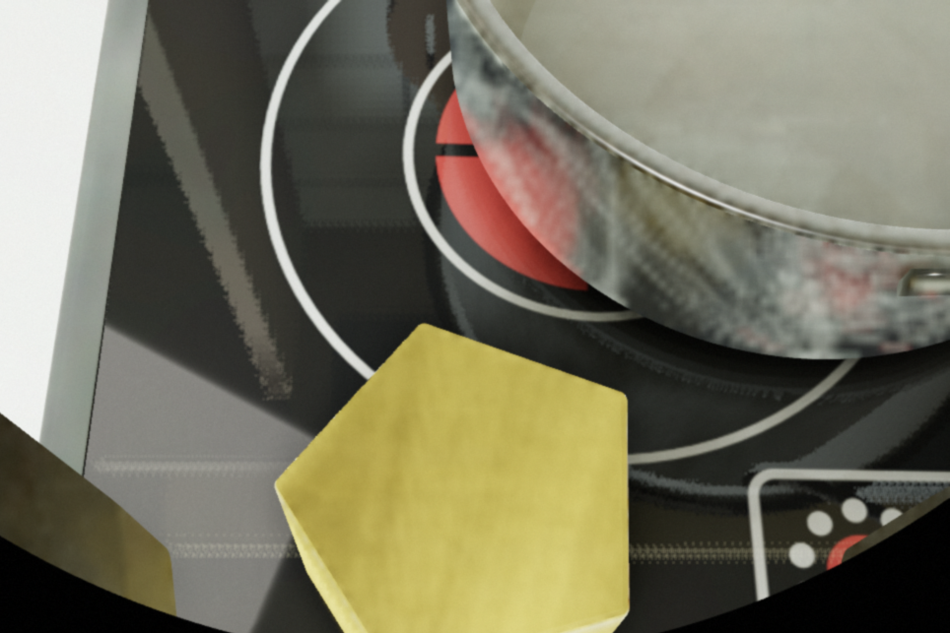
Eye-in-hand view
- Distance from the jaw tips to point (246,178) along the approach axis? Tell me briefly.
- 3.7 inches forward.
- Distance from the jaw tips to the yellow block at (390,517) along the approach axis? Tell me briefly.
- 0.7 inches forward.
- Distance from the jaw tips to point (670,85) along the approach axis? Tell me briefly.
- 4.2 inches forward.
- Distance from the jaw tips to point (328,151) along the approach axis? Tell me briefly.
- 3.9 inches forward.
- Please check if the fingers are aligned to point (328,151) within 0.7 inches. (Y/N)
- N.
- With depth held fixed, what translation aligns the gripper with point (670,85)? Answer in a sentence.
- That's 1.3 inches to the right and 1.2 inches up.
